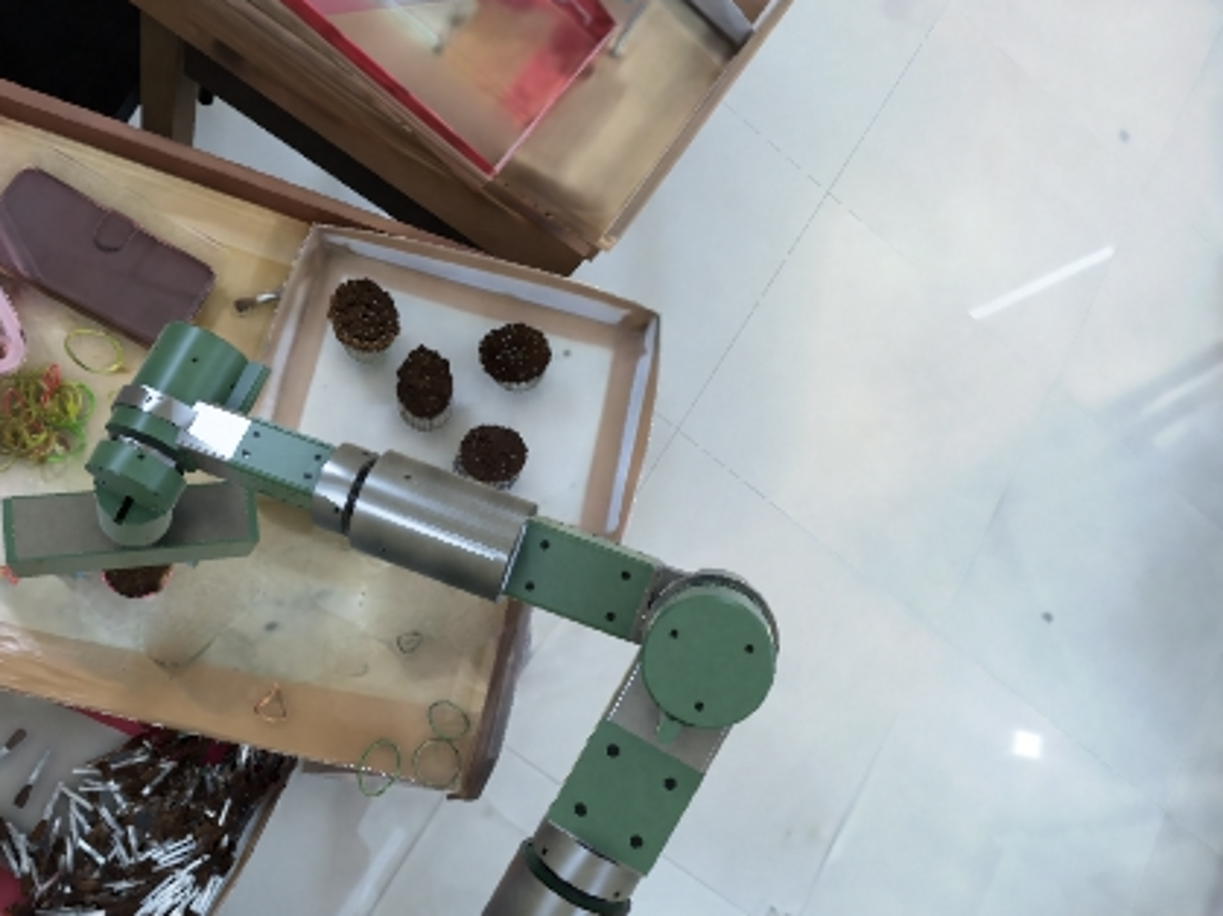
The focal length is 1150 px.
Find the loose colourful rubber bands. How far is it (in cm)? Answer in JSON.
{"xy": [45, 439], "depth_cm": 93.6}
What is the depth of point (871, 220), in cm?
229.1
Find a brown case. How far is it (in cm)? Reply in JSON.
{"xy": [24, 246], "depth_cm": 94.7}
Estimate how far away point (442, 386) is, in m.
1.001
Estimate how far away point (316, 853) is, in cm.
164.4
